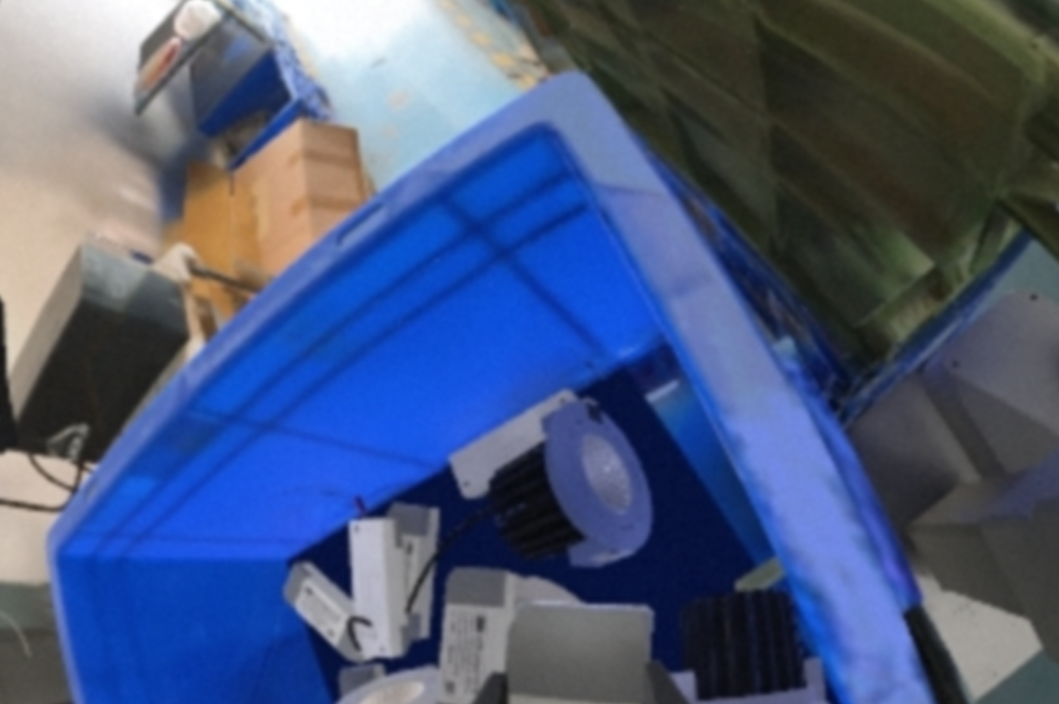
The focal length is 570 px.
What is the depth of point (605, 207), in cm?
14.7
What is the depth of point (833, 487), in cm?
11.8
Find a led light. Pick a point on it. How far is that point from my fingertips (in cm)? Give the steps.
Where the fingertips would meet: pixel (574, 685), depth ≈ 11.3 cm
Led light: pixel (549, 515), depth ≈ 29.3 cm
Ahead = object depth - fingertip depth = 29.3 - 11.3 = 18.0 cm
Right of the fingertips ≈ -1.0 cm
Down from the fingertips ≈ -1.2 cm
Straight-line distance = sqrt(ahead^2 + right^2 + down^2) = sqrt(18.0^2 + (-1.0)^2 + (-1.2)^2) = 18.1 cm
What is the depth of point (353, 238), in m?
0.178
